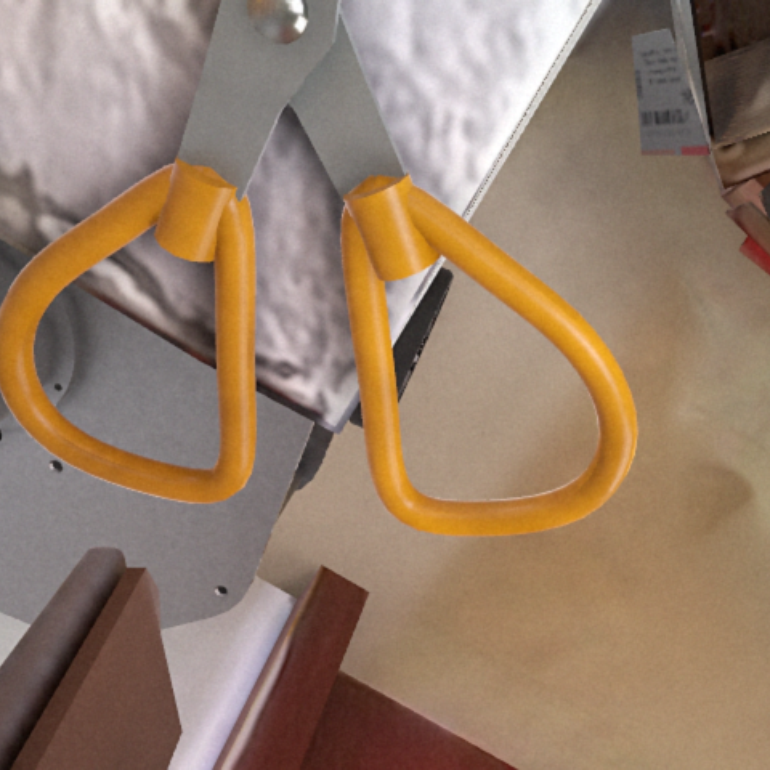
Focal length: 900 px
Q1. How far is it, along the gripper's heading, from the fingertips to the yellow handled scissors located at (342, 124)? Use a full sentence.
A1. Along the tool axis, the yellow handled scissors located at (342, 124) sit beyond the tool tip by 3.0 inches.

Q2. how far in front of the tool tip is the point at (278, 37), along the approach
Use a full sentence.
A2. The point at (278, 37) lies ahead of the gripper tips, along the gripper axis, by 2.9 inches.

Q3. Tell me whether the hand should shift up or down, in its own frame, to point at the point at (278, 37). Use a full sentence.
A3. For pointing at the point at (278, 37), the required vertical shift in the gripper frame is up.

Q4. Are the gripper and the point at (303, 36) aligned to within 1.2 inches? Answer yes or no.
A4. no

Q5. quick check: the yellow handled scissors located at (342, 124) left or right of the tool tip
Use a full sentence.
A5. To bring the tool in line with the yellow handled scissors located at (342, 124), nudge it left.

